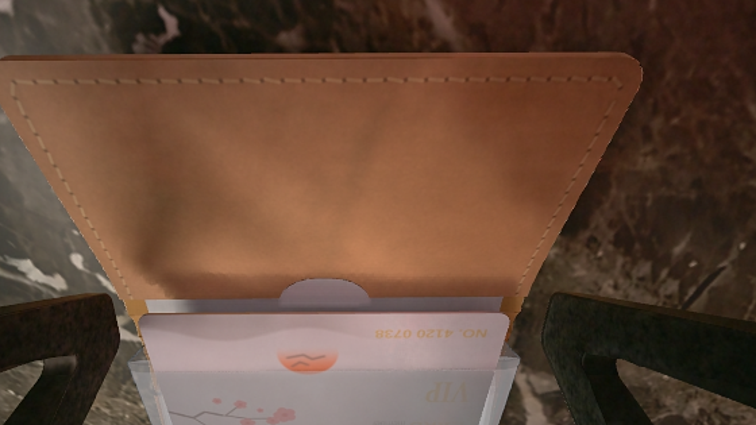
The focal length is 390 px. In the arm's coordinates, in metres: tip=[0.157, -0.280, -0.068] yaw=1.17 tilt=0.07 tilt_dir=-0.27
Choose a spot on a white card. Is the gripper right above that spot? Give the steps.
White card: at (226, 346)
Going straight down, the gripper lands at: (330, 286)
Gap right in the image: about -0.025 m
Gap up in the image: about -0.011 m
Image right, in the arm's axes = (cos(yaw), sin(yaw)) = (cos(1.17), sin(1.17)) = (0.390, 0.921)
Image up, in the arm's axes = (-sin(yaw), cos(yaw)) = (-0.921, 0.390)
Move = gap right * image right + gap up * image up = -0.025 * (0.390, 0.921) + (-0.011) * (-0.921, 0.390) = (0.000, -0.027) m
Goal = tip + move = (0.157, -0.280) + (0.000, -0.027) = (0.157, -0.307) m
Distance to move = sqrt(0.000^2 + (-0.027)^2) = 0.027 m
Lined up (within 0.02 m)? 0.027 >= 0.02, so no
